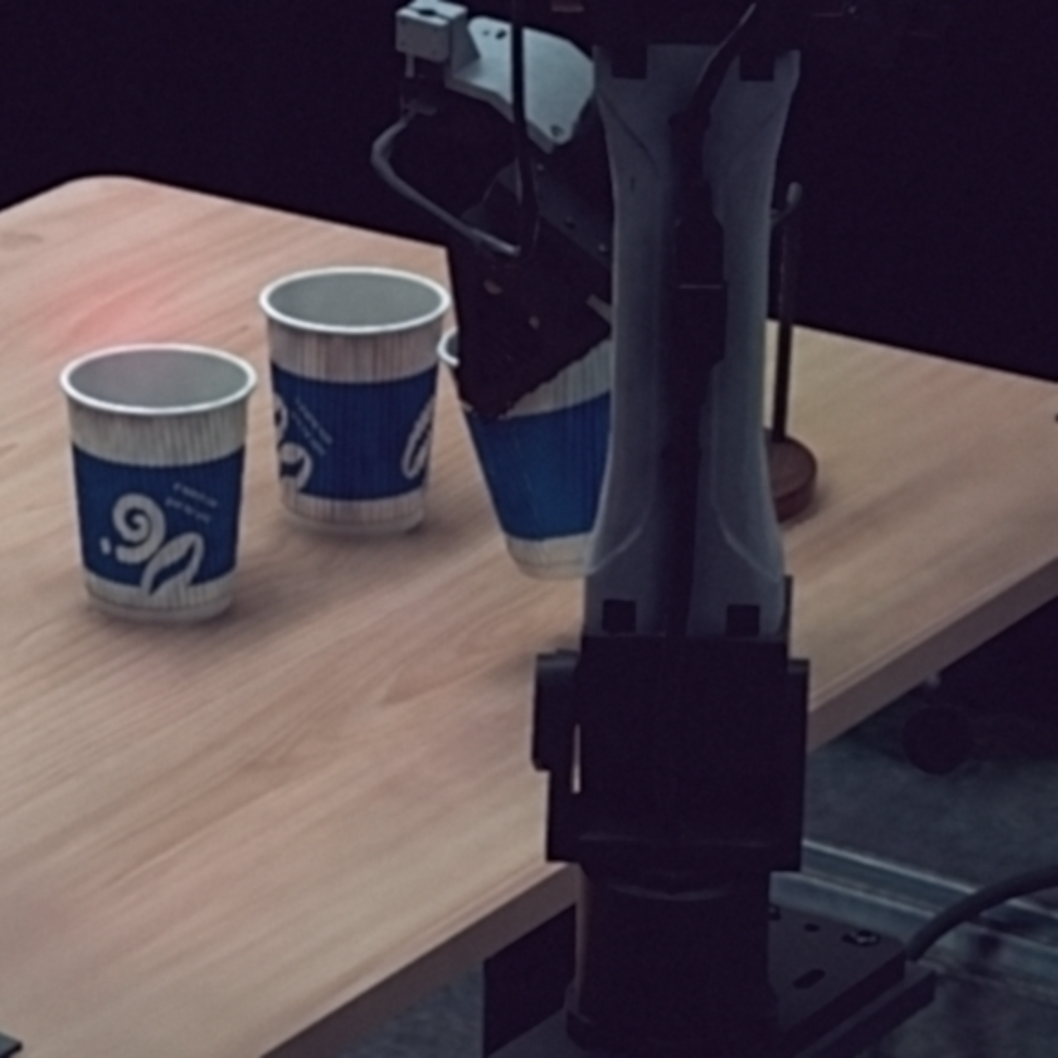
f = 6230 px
### How long is the paper cup at (371, 393) from one end to the other, in feet?
approximately 0.4 ft

### Find the distance between the paper cup at (371, 393) and the camera. Use feet.
approximately 8.1 ft

### Please check if the paper cup at (371, 393)'s width goes beyond 0.5 ft. (yes/no)
no

### How far does the paper cup at (371, 393) sit from the brown round cup holder at (788, 493), in feet?
approximately 0.6 ft

